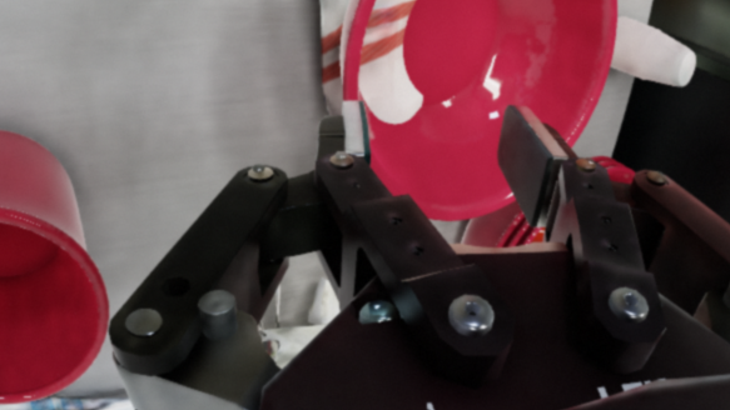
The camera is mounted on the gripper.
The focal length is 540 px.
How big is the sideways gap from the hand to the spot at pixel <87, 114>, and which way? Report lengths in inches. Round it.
The off-center distance of the spot at pixel <87, 114> from the gripper centerline is 6 inches to the left.
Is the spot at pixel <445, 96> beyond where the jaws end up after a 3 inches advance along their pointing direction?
Yes.
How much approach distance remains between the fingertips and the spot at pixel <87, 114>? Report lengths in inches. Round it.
Projected onto the approach axis, the distance from the fingertips to the spot at pixel <87, 114> comes to 2 inches.
